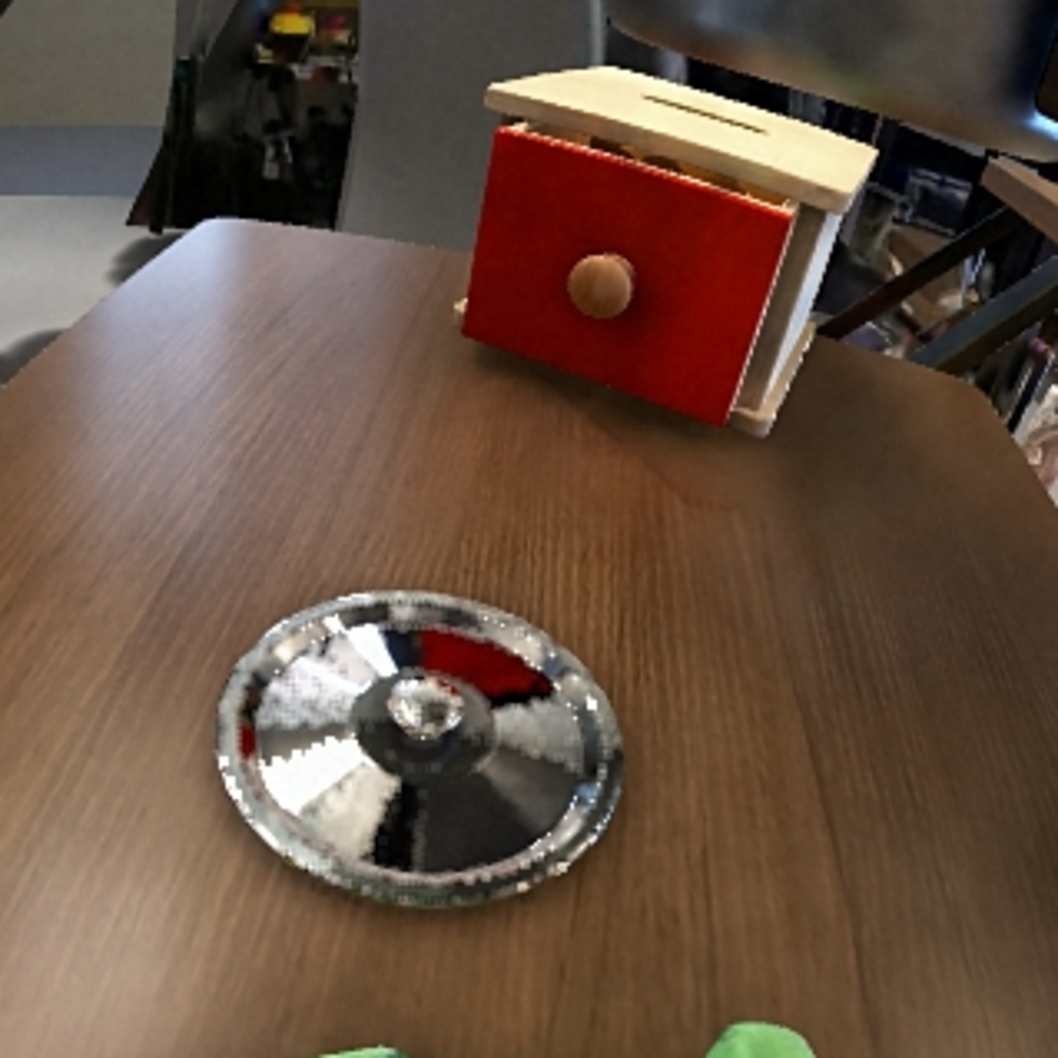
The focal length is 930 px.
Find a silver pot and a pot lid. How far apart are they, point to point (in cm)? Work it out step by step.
Silver pot: pixel (791, 14), depth ≈ 10.8 cm
Pot lid: pixel (426, 691), depth ≈ 21.5 cm
Gap in the image plane ≈ 11.8 cm
Depth gap = 21.5 − 10.8 = 10.7 cm
Total distance = √(gap in the image plane² + depth gap²) = √(11.8² + 10.7²) = 15.9 cm
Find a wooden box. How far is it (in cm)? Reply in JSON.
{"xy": [588, 240], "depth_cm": 32.8}
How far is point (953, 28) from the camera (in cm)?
10.2
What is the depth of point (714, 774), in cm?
23.1
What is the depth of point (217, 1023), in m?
0.158
